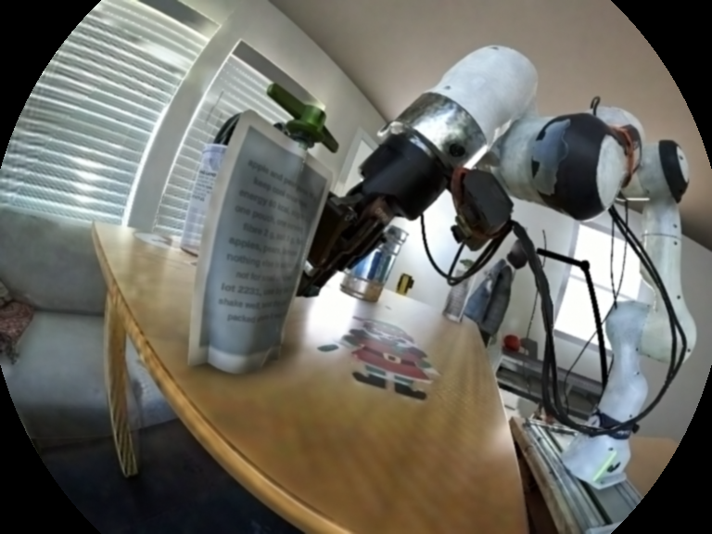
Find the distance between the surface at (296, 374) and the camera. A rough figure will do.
Maybe 0.12 meters.

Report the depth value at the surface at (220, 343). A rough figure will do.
0.10 meters or so.

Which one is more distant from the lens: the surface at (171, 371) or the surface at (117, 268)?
The surface at (117, 268) is deeper.

